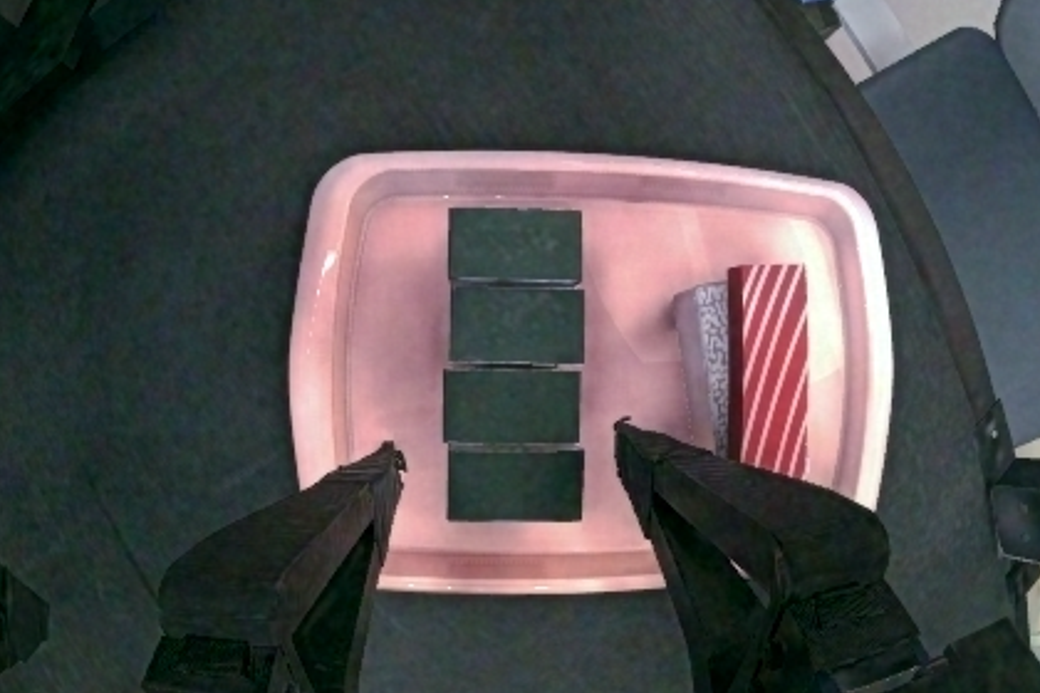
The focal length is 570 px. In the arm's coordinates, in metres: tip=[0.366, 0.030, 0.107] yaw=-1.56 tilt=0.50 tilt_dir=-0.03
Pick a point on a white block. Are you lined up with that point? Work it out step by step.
White block: at (699, 320)
Where the gripper would land: (507, 441)
Gap right in the picture ~ 0.064 m
Gap up in the picture ~ 0.032 m
Picture right, in the arm's axes = (cos(yaw), sin(yaw)) = (cos(-1.56), sin(-1.56)) = (0.011, -1.000)
Picture up, in the arm's axes = (-sin(yaw), cos(yaw)) = (1.000, 0.011)
Move = gap right * picture right + gap up * picture up = 0.064 * (0.011, -1.000) + 0.032 * (1.000, 0.011) = (0.033, -0.064) m
Goal = tip + move = (0.366, 0.030) + (0.033, -0.064) = (0.399, -0.034) m
Distance to move = sqrt(0.033**2 + (-0.064)**2) = 0.072 m
Lined up (within 0.02 m)? 0.072 >= 0.02, so no
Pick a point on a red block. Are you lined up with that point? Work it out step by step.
Red block: at (756, 384)
Where the gripper would land: (507, 441)
Gap right in the picture ~ 0.077 m
Gap up in the picture ~ 0.011 m
Picture right, in the arm's axes = (cos(yaw), sin(yaw)) = (cos(-1.56), sin(-1.56)) = (0.011, -1.000)
Picture up, in the arm's axes = (-sin(yaw), cos(yaw)) = (1.000, 0.011)
Move = gap right * picture right + gap up * picture up = 0.077 * (0.011, -1.000) + 0.011 * (1.000, 0.011) = (0.012, -0.077) m
Goal = tip + move = (0.366, 0.030) + (0.012, -0.077) = (0.378, -0.047) m
Distance to move = sqrt(0.012**2 + (-0.077)**2) = 0.078 m
Lined up (within 0.02 m)? 0.078 >= 0.02, so no
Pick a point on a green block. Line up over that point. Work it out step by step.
Green block: at (496, 335)
Where the gripper would land: (507, 441)
Gap right in the picture ~ -0.002 m
Gap up in the picture ~ 0.030 m
Picture right, in the arm's axes = (cos(yaw), sin(yaw)) = (cos(-1.56), sin(-1.56)) = (0.011, -1.000)
Picture up, in the arm's axes = (-sin(yaw), cos(yaw)) = (1.000, 0.011)
Move = gap right * picture right + gap up * picture up = -0.002 * (0.011, -1.000) + 0.030 * (1.000, 0.011) = (0.030, 0.002) m
Goal = tip + move = (0.366, 0.030) + (0.030, 0.002) = (0.396, 0.032) m
Distance to move = sqrt(0.030**2 + 0.002**2) = 0.030 m
Already lined up (within 0.02 m)? 0.030 >= 0.02, so no
